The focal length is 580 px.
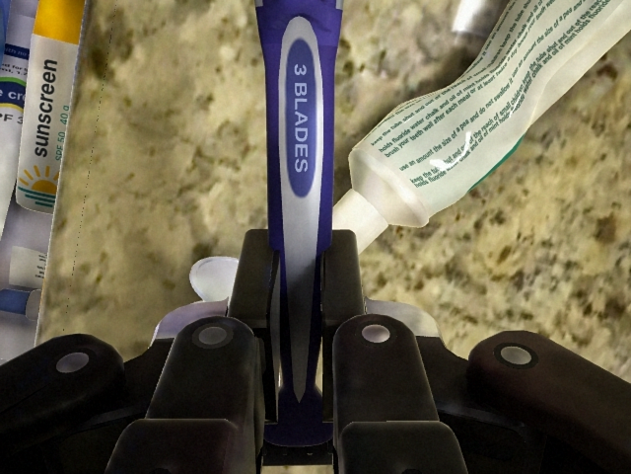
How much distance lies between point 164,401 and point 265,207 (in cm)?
15.1

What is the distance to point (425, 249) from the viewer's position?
228mm

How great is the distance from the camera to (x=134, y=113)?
205mm

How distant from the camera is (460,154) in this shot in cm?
18.7

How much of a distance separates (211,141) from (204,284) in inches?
2.07

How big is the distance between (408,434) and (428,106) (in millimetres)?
144

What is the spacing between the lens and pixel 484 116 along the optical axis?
0.609 ft

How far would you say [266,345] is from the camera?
0.093m

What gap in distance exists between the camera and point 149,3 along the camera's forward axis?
19.6cm

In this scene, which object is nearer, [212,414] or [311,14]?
[212,414]

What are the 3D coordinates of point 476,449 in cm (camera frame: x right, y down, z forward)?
(2.2, 2.8, 7.8)

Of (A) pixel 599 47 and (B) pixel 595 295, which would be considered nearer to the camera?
(A) pixel 599 47

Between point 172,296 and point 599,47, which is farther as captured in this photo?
point 172,296

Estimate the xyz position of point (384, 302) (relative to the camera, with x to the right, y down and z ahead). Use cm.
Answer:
(1.2, 1.1, 10.1)

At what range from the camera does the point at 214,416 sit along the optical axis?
68mm

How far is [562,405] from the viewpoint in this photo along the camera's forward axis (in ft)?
0.227

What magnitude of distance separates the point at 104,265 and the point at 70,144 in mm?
45
